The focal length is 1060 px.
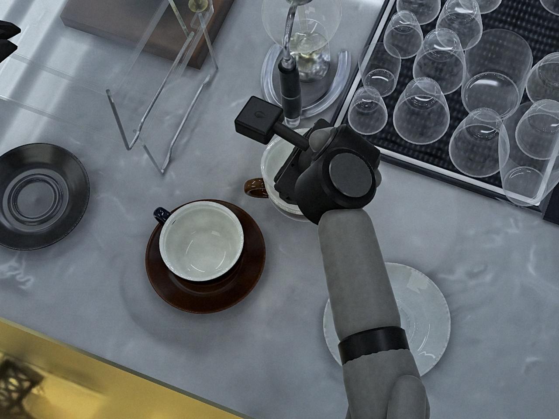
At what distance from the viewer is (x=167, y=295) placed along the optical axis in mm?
1334

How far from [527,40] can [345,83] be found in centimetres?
25.4

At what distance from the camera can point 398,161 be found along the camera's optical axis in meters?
1.387

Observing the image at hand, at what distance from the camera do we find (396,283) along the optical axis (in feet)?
4.329

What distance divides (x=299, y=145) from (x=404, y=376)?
321 millimetres

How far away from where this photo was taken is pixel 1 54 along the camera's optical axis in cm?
97.4

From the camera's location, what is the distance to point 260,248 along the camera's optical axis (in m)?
1.345

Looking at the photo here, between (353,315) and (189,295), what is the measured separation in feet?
1.381

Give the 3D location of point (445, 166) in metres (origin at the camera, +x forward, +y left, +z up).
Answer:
(1.378, -0.216, 0.055)

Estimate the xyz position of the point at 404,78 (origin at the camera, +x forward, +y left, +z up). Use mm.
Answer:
(1433, -169, 178)

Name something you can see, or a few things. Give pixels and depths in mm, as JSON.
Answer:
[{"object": "glass siphon coffee maker", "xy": [316, 21], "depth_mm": 1302}, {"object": "cup", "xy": [214, 252], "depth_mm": 1353}]

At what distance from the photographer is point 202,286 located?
134.5 cm

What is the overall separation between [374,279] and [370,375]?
0.293 feet

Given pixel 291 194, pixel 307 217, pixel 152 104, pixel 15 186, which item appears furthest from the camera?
pixel 15 186

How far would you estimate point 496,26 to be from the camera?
1450 mm

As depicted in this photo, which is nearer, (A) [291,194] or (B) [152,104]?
(A) [291,194]

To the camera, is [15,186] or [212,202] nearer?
[212,202]

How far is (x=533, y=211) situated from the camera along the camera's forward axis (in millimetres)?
1348
